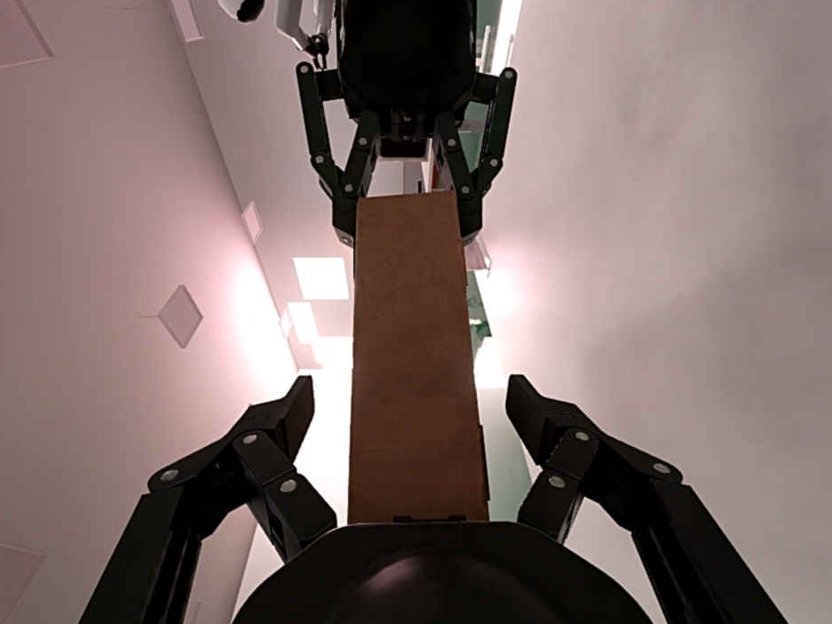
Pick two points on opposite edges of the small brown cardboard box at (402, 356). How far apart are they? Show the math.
Physical size ≈ 5.1 cm
Endpoints: (352, 358), (473, 355)
Size in the image = √((473 − 352)² + (358 − 355)²) = 121 px
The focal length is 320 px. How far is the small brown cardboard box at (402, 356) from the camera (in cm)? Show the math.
Depth = focal length × physical size ÷ size in the image = 320 × 5.1 ÷ 121 = 13.5 cm
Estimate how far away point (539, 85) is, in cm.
51.4
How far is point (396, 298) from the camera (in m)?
0.146
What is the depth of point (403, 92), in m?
0.170
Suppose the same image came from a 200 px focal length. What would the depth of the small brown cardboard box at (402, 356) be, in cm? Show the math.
Depth = focal length × physical size ÷ size in the image = 200 × 5.1 ÷ 121 = 8.4 cm
